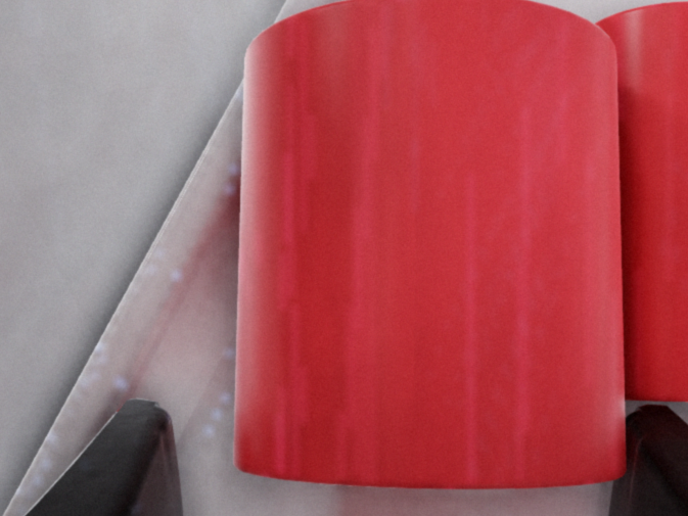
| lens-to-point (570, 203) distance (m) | 0.096 |
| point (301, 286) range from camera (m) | 0.096 |
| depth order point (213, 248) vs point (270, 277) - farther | point (213, 248) |
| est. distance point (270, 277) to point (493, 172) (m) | 0.026 |
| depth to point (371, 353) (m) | 0.091 |
